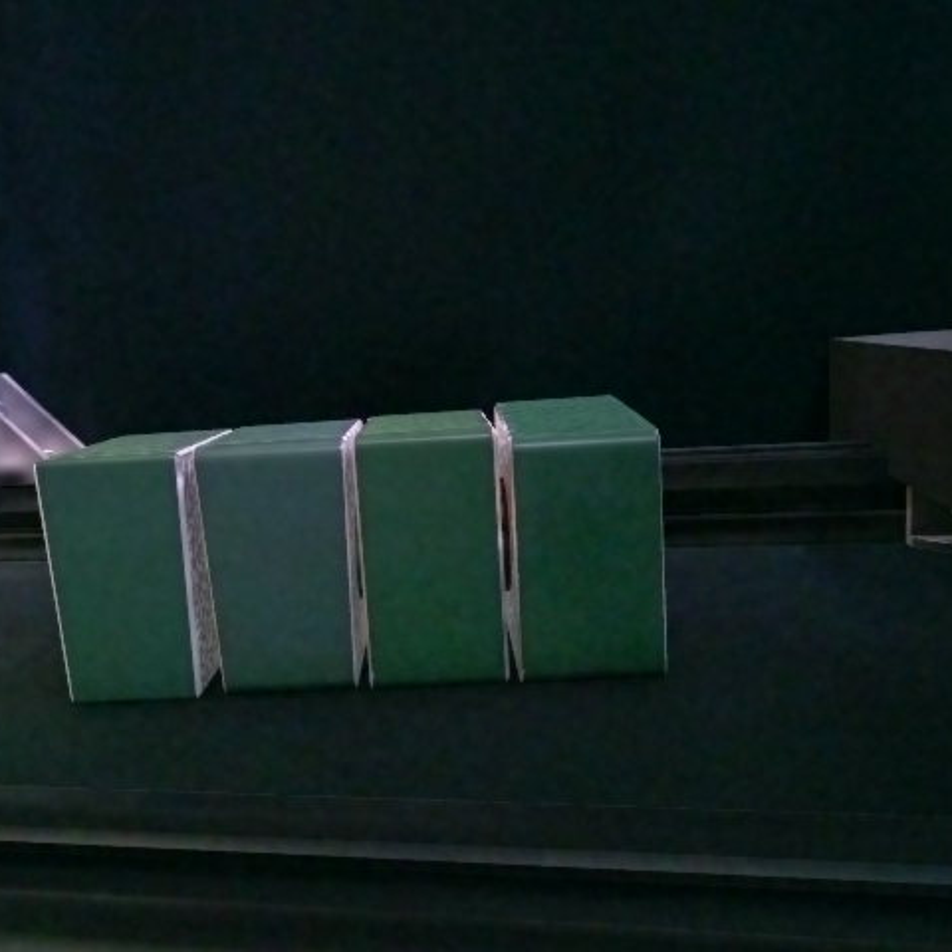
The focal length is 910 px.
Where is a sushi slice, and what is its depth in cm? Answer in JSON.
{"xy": [419, 516], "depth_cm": 12.9}
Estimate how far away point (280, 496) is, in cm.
13.0
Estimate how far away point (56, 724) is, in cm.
13.2
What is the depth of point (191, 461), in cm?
13.6
